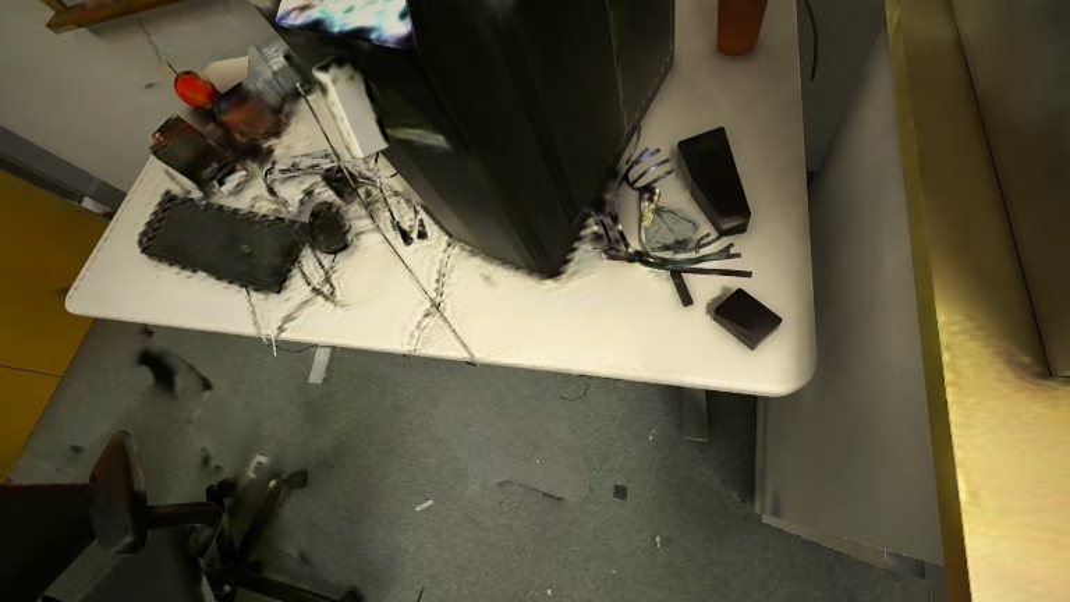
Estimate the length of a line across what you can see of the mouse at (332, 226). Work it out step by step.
Physical span ≈ 7.6 cm
Endpoints: (310, 238), (348, 219)
Span in the image = √((348 − 310)² + (238 − 219)²) = 42 px
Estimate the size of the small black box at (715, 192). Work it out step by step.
Physical span ≈ 15.5 cm
Endpoints: (697, 135), (730, 235)
Span in the image = √((730 − 697)² + (235 − 135)²) = 105 px
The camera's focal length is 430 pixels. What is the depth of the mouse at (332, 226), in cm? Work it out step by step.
Depth = focal length × physical span / span in the image = 430 × 7.6 / 42 = 77.8 cm
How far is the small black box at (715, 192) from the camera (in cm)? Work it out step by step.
Depth = focal length × physical span / span in the image = 430 × 15.5 / 105 = 63.5 cm
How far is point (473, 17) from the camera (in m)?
0.33
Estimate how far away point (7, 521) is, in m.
0.80
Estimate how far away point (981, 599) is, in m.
0.27
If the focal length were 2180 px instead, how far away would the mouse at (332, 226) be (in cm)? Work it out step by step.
Depth = focal length × physical span / span in the image = 2180 × 7.6 / 42 = 394.5 cm
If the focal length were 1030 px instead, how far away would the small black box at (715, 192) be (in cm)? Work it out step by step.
Depth = focal length × physical span / span in the image = 1030 × 15.5 / 105 = 152.0 cm
